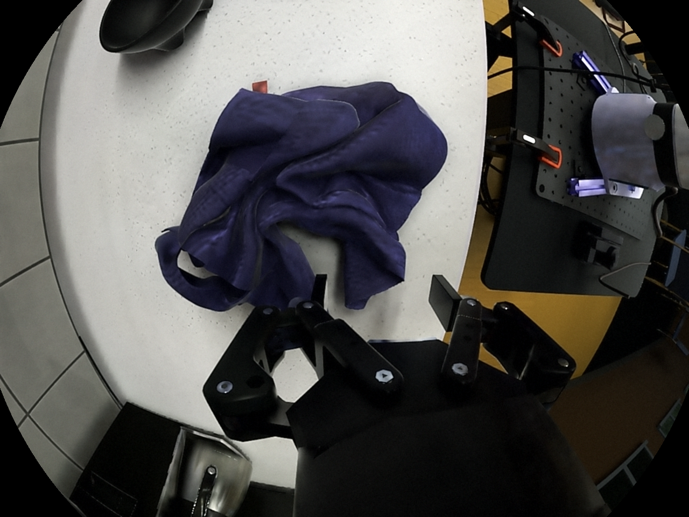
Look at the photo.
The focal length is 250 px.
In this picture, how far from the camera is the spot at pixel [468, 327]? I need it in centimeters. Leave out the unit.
9.1
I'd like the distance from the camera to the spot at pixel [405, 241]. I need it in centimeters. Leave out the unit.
22.6
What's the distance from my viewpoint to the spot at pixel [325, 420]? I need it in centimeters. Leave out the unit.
6.1
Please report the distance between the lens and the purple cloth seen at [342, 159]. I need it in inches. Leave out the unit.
5.5
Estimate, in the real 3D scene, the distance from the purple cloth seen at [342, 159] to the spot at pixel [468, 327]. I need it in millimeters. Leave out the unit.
111
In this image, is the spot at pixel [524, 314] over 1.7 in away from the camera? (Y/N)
Y
